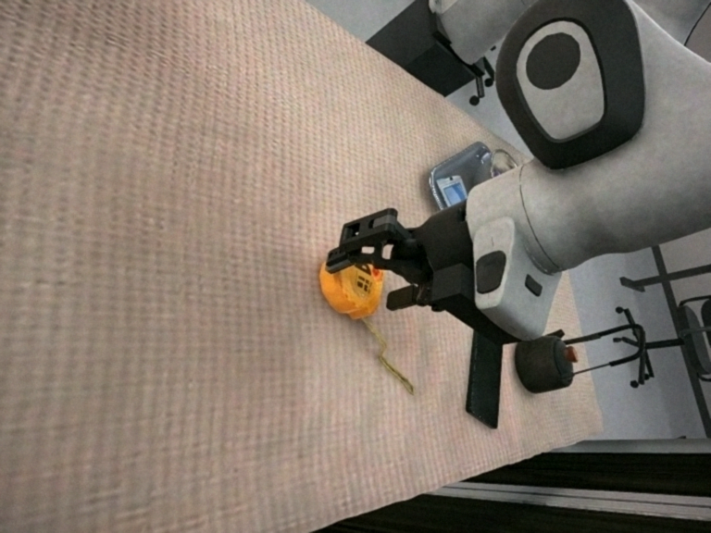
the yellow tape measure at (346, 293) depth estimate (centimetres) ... 46.2
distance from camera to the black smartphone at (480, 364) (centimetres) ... 64.8
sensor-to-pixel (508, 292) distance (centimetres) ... 31.0
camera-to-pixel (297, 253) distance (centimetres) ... 47.1
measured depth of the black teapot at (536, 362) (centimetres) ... 70.9
